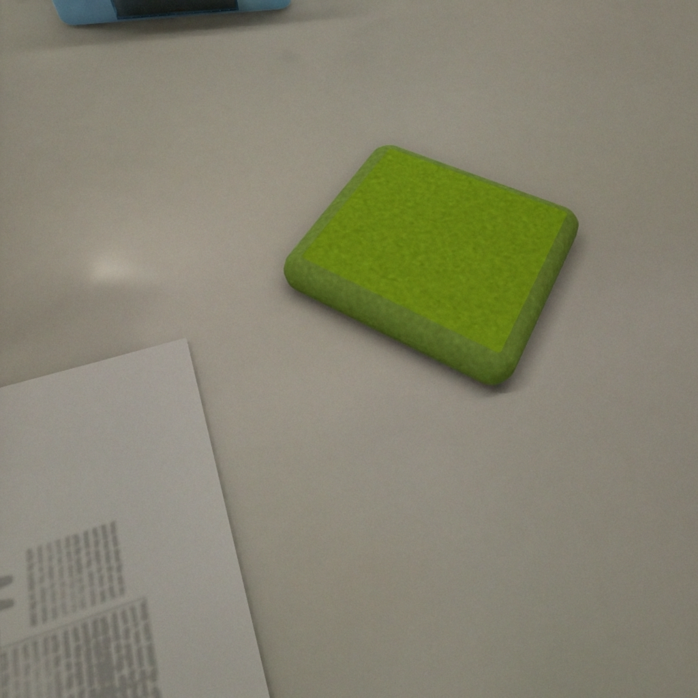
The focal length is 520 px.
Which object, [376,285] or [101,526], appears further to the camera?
[376,285]

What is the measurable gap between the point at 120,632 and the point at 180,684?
1.40 inches

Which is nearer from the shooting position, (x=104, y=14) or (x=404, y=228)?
(x=404, y=228)

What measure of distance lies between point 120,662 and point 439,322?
22.1cm

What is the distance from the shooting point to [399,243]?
31.7 centimetres

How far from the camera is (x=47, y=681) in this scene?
0.729ft

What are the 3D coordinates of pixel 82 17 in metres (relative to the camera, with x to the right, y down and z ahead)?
(-0.220, -0.274, 0.430)

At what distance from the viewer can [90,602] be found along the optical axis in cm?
23.6

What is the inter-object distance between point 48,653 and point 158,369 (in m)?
0.139

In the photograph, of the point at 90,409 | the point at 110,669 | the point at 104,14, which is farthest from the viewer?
the point at 104,14

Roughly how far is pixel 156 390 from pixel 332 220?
0.475 ft

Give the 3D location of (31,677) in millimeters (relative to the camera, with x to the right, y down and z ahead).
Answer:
(-136, 140, 223)

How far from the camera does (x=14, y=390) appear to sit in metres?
0.282

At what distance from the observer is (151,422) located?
0.907 feet

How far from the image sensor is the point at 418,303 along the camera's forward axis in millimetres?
294

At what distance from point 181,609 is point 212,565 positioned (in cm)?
2.2

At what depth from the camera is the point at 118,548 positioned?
0.812 feet

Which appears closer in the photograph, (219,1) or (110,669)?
(110,669)

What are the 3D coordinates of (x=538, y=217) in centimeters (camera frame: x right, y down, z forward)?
(11.9, -8.3, 32.8)

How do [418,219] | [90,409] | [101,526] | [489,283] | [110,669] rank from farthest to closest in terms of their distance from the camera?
[418,219] > [489,283] > [90,409] > [101,526] > [110,669]

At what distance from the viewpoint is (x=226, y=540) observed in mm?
251

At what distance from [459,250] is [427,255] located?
0.067ft

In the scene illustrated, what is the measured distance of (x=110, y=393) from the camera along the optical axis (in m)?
0.283
